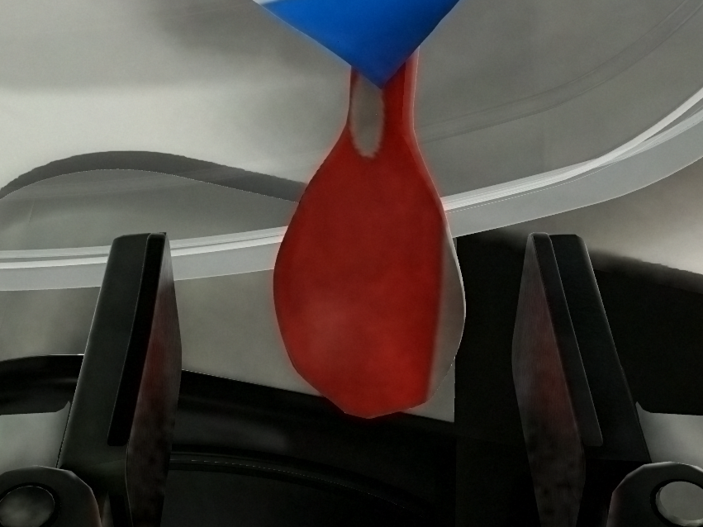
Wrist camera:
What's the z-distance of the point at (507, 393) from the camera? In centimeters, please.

approximately 21.3 cm

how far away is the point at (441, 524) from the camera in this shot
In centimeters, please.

approximately 20.3 cm

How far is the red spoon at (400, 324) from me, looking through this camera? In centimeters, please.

approximately 15.7 cm

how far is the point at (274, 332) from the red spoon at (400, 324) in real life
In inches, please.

approximately 2.1 in

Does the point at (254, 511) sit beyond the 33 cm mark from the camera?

no

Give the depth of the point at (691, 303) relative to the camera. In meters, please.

approximately 0.236 m

